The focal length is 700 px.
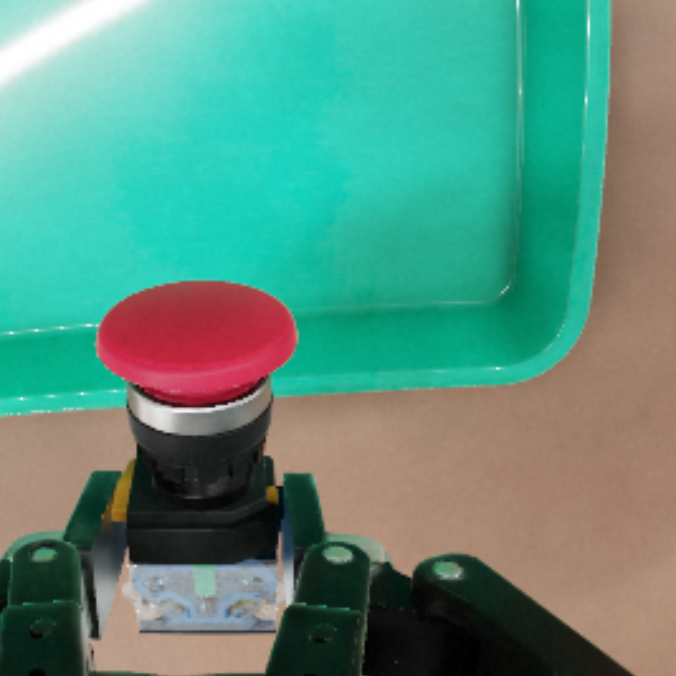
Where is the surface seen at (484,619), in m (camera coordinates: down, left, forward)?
(0.042, -0.023, 0.099)

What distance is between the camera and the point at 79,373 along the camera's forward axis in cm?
22.9

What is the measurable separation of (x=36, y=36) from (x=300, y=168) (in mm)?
97

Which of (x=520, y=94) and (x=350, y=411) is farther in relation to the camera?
(x=350, y=411)

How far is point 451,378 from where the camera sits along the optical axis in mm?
237

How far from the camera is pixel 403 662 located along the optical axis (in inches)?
4.35

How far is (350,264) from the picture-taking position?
0.796ft

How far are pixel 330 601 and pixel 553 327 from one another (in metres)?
0.16

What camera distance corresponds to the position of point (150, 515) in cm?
13.6

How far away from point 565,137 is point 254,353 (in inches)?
5.69

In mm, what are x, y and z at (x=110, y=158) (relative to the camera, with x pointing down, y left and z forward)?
(-61, 73, 217)

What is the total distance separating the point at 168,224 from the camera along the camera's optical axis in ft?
0.75

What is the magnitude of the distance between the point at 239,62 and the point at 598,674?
195 mm

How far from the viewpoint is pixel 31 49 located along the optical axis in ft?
0.65

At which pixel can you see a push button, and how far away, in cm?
[191,510], 13.8 cm

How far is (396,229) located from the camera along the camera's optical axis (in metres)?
0.24

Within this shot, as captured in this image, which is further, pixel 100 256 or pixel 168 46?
pixel 100 256

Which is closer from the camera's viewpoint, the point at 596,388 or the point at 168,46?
the point at 168,46
